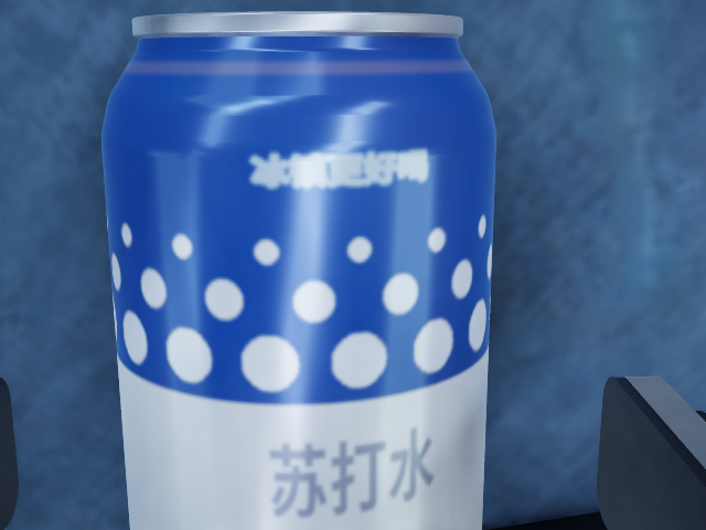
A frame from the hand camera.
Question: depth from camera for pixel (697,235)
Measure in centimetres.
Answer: 18.2 cm.

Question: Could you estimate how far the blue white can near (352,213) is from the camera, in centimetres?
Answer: 11.4 cm.

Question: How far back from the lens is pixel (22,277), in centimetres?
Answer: 18.4 cm.

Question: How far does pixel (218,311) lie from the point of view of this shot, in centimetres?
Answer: 11.8 cm.

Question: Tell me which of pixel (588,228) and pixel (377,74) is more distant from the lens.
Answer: Pixel (588,228).

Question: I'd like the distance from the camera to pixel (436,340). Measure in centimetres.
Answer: 12.6 cm.

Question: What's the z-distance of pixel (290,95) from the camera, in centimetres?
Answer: 11.2 cm.

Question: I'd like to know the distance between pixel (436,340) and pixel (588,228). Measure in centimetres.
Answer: 7.0 cm.

